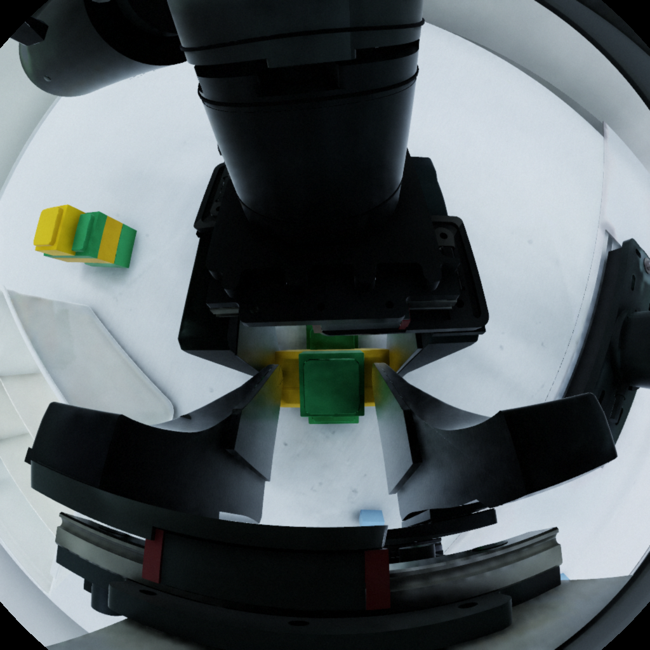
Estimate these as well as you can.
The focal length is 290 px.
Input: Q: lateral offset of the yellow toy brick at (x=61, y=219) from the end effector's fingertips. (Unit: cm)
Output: 17.4 cm left
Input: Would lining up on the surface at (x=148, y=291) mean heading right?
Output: no
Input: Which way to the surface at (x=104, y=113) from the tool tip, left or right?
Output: left
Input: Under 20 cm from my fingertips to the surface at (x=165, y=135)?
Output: no
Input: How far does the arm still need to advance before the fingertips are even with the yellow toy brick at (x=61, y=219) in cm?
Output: 5.9 cm
